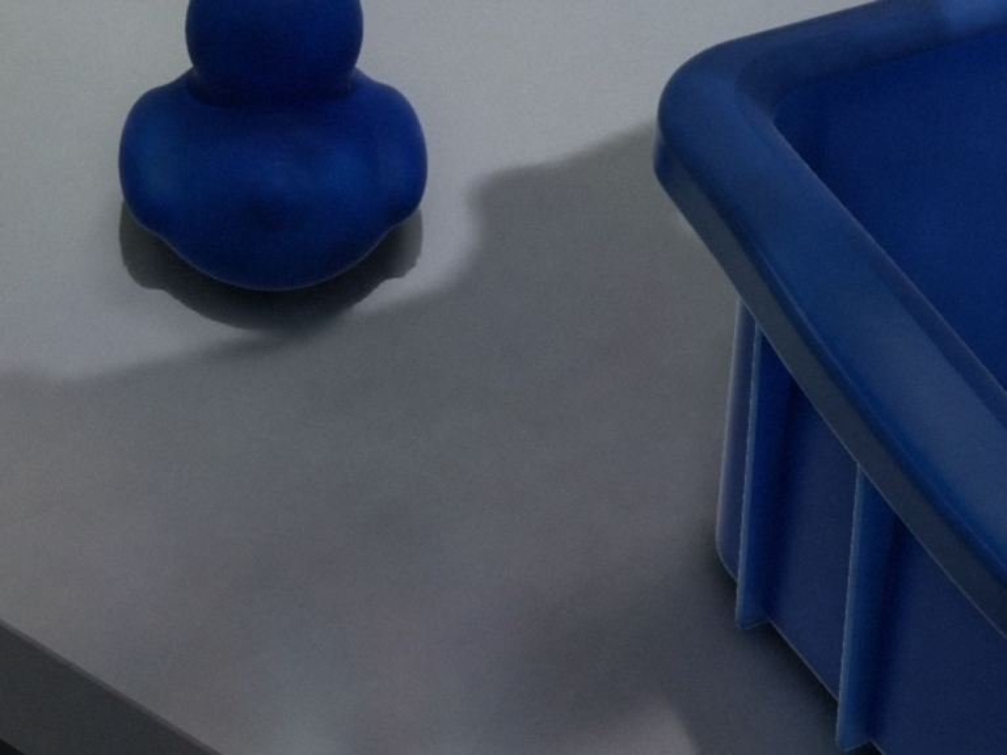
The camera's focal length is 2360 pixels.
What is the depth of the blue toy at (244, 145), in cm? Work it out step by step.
Physical size ≈ 4.7 cm
Edge pixels: (119, 145), (426, 145)
Size in the image = 426 - 119 = 307 px
Depth = focal length · physical size / size in the image = 2360 · 4.7 / 307 = 36.1 cm
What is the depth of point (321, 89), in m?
0.352
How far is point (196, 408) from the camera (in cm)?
33.9
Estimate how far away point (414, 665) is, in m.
0.301
